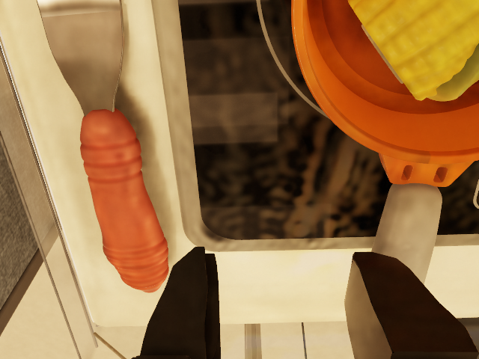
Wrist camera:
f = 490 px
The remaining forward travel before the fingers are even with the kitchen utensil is 5 cm.
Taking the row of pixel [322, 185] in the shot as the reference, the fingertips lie below it.
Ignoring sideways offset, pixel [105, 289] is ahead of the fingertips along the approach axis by 5 cm.
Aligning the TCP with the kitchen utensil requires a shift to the left.
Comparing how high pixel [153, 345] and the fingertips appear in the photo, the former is lower.
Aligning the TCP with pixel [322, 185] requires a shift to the right.
